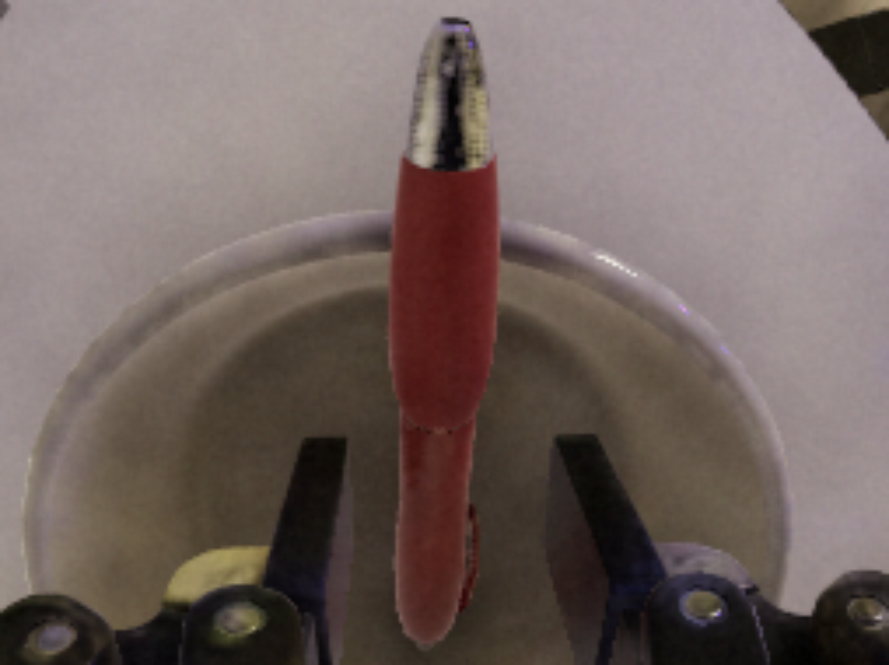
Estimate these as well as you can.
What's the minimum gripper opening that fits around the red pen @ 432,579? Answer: 1.3cm
